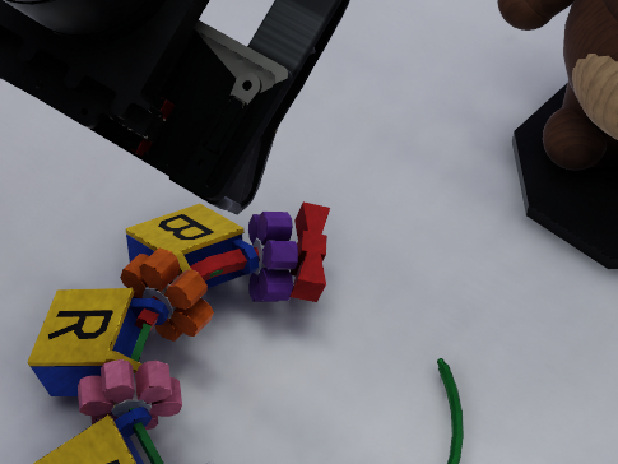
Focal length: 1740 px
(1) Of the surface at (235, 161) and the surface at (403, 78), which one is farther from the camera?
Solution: The surface at (403, 78) is deeper.
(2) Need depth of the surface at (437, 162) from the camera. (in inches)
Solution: Somewhere near 36.2 inches.
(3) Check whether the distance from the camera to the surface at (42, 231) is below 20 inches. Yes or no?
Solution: no
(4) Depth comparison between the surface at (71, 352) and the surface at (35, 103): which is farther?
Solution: The surface at (35, 103), by depth.
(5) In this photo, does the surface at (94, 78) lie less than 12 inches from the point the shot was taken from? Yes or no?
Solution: no
